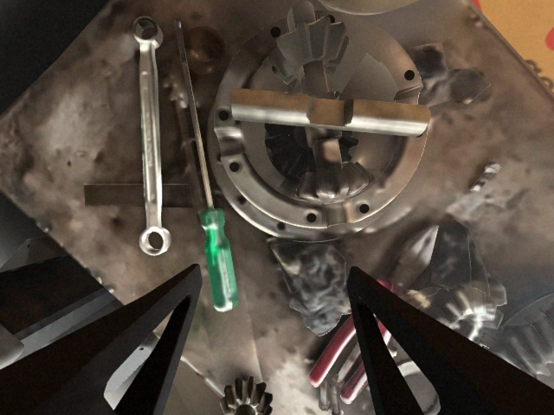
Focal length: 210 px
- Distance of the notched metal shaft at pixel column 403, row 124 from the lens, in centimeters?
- Somewhere near 13.8cm.
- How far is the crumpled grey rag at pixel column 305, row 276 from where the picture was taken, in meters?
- 0.225m or so.
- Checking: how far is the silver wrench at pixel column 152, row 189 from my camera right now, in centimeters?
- Estimated at 23.1cm.
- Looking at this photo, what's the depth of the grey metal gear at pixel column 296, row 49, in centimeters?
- Approximately 15.0cm.
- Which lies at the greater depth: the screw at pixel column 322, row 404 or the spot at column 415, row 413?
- The screw at pixel column 322, row 404 is further away.
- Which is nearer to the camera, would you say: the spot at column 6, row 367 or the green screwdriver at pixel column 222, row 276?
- Looks like the spot at column 6, row 367.
